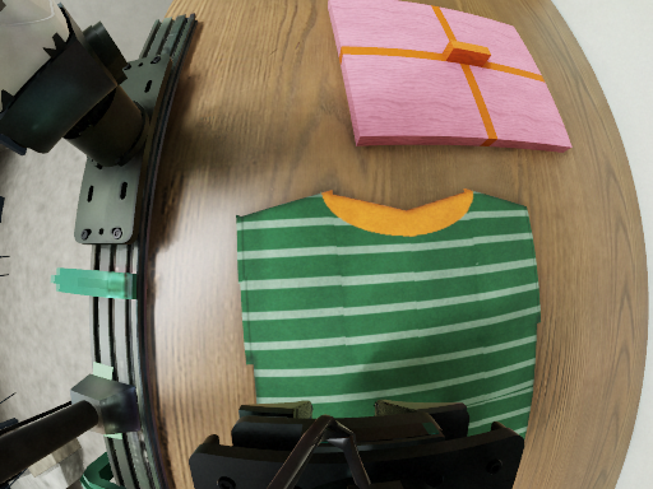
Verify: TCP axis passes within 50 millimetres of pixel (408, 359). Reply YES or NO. NO.
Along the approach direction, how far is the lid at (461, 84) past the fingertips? 90 millimetres.
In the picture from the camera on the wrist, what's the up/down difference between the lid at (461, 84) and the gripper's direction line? 298 millimetres up.
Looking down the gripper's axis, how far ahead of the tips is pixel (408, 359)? 86 millimetres.
